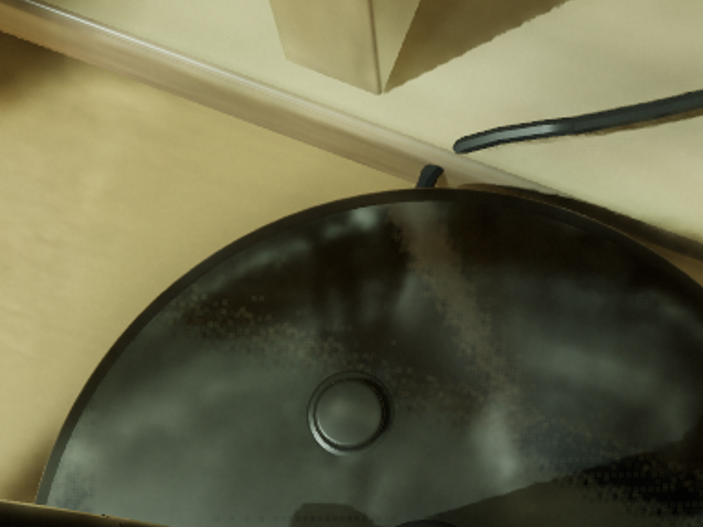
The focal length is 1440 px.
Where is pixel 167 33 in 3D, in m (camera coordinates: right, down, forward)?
(-0.029, -0.036, 0.231)

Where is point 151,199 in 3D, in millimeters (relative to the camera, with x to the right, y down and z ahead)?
(-33, -11, 245)

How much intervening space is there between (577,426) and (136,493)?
6.4 cm

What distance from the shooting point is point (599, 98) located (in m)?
0.224

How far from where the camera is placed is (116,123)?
0.248 meters

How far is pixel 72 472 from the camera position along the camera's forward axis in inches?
8.35

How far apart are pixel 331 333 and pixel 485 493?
3.2cm

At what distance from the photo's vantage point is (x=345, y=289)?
211mm

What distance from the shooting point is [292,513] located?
0.205m

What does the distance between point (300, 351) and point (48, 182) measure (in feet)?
0.204

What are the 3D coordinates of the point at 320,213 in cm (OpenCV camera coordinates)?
(-0.5, -0.7, 21.5)

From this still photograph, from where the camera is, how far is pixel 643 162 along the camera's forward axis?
22.2 centimetres

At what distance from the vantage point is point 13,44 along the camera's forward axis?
252 millimetres

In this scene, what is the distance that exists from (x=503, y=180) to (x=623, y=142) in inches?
0.77

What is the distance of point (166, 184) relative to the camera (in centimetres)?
24.5

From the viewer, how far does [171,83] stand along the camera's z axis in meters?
0.241
